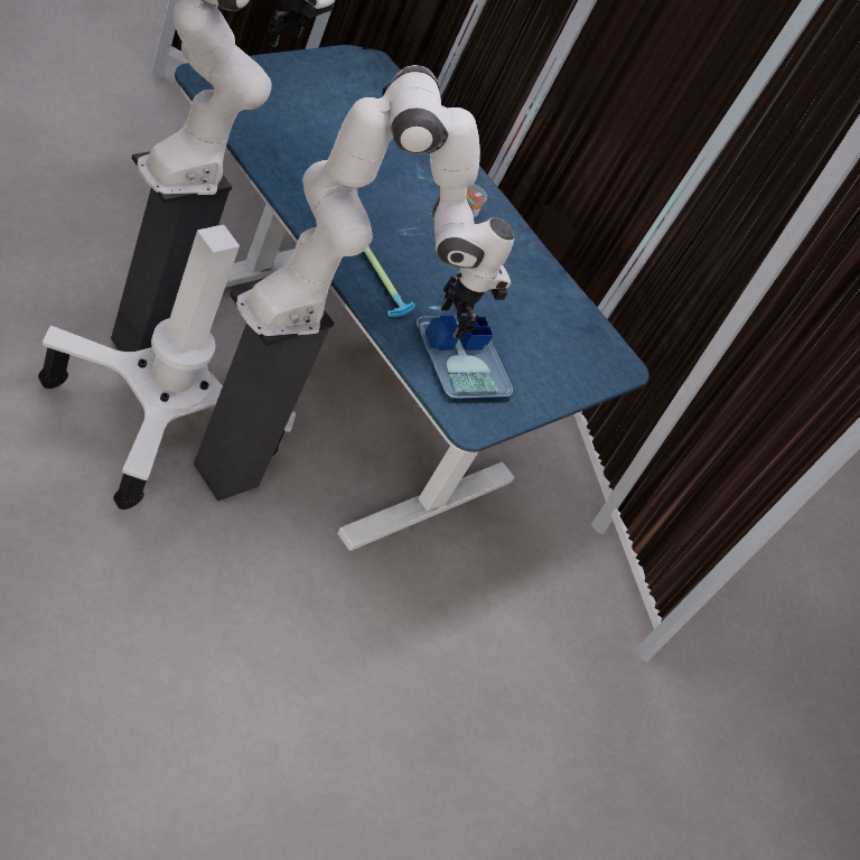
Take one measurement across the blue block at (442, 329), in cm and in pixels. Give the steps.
Real span ~ 8.8 cm
Edge pixels: (442, 315), (442, 350)
Span in the image = 350 - 315 = 35 px
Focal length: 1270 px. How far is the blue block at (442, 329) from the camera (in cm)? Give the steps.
Depth = focal length * real span / span in the image = 1270 * 8.8 / 35 = 319.3 cm
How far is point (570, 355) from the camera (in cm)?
343.0
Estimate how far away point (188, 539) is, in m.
3.498
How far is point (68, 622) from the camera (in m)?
3.216
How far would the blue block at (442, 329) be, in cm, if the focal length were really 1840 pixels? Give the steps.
Depth = focal length * real span / span in the image = 1840 * 8.8 / 35 = 462.6 cm
